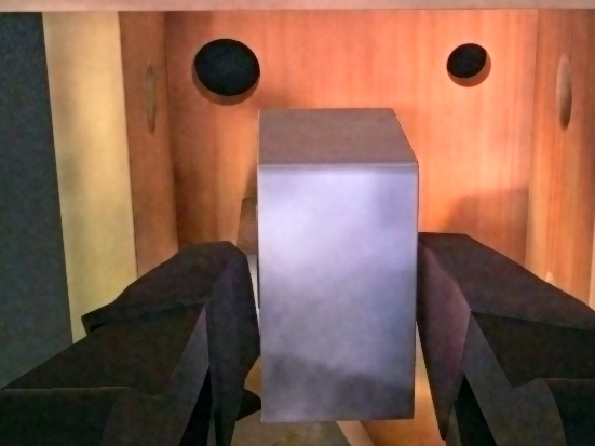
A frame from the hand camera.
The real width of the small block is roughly 2.1 centimetres.
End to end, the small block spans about 4.8 centimetres.
